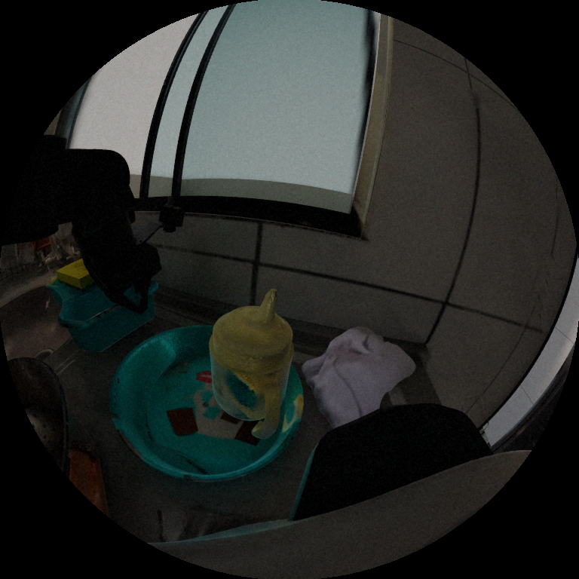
The distance from the camera to the yellow baby sippy cup seen at <264, 386> comes out to 5.4 in.
Seen from the camera, the window sash seen at <273, 135> lies further off than the spot at pixel <103, 353> by about 2.6 in.
The image puts the sliding window seen at <353, 228> at a depth of 11.3 in.
The distance from the camera to the white dish cloth seen at <368, 359> comes out to 7.3 in.
Seen from the camera, the spot at pixel <201, 497> lies at a depth of 3.5 in.
Relative to the camera, the spot at pixel <364, 408> sits at a depth of 6.4 in.
A straight line from the white dish cloth seen at <368, 359> to the sliding window seen at <353, 228> would be 7.7 in long.
